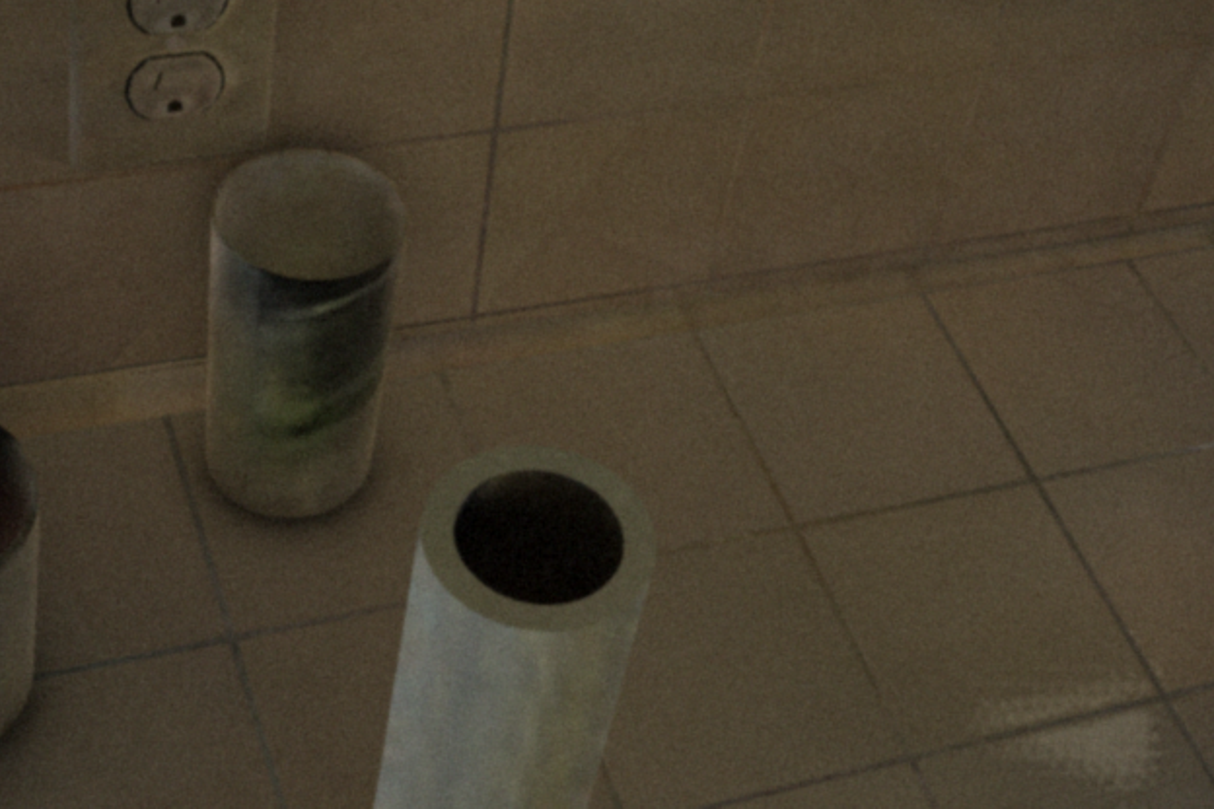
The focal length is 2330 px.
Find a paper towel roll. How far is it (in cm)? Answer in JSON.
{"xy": [530, 561], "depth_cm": 60.8}
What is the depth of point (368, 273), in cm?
81.9
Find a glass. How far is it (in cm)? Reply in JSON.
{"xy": [285, 391], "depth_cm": 85.0}
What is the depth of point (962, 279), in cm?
107.4
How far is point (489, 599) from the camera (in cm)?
55.1
